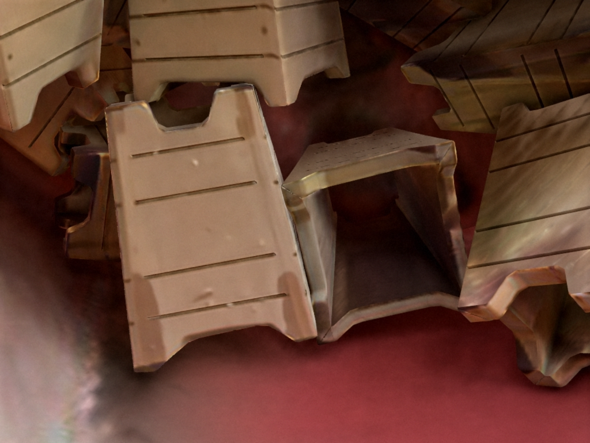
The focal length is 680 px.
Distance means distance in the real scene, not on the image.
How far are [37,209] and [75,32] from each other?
152 mm

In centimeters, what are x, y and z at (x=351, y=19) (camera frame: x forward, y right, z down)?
(40.0, 3.3, -11.8)

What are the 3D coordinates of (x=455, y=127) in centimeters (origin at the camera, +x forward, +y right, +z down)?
(34.9, 8.2, -4.8)

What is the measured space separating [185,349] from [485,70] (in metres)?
0.194

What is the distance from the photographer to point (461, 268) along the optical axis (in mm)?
321

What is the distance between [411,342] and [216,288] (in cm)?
10.8

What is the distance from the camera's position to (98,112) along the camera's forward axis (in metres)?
0.354

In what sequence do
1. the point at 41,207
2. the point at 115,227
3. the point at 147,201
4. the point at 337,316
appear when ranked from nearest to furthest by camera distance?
the point at 147,201
the point at 337,316
the point at 115,227
the point at 41,207

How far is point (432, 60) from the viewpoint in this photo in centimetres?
32.0

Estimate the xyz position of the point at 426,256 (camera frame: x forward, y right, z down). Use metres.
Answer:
(0.353, 0.068, 0.018)

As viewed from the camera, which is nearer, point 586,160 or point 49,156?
point 586,160

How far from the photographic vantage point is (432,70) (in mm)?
322

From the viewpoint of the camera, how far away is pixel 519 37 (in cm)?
29.0

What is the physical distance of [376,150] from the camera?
12.63 inches

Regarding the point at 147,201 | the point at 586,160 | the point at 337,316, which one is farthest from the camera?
the point at 337,316

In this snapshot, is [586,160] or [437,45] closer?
[586,160]

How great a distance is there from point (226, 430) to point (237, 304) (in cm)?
5.3

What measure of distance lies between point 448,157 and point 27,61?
0.572ft

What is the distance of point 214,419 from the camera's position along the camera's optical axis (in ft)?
0.962

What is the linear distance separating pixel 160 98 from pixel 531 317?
7.52 inches

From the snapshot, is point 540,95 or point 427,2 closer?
point 540,95

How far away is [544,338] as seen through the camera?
28.0cm

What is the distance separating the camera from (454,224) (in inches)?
12.40
